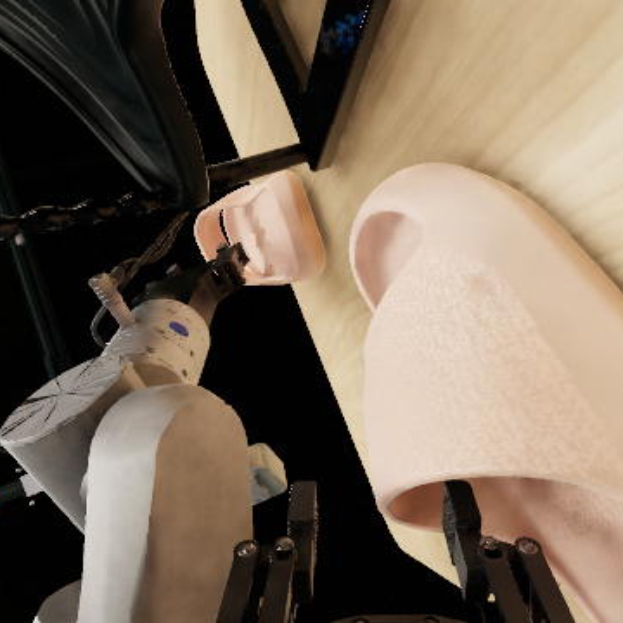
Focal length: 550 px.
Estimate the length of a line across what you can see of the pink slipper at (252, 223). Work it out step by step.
True span ≈ 10.8 cm
Edge pixels: (240, 187), (274, 285)
Span in pixels = √((274 - 240)² + (285 - 187)²) = 104 px
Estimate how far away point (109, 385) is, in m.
0.227
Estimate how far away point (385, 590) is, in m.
1.450
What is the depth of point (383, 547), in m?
1.487
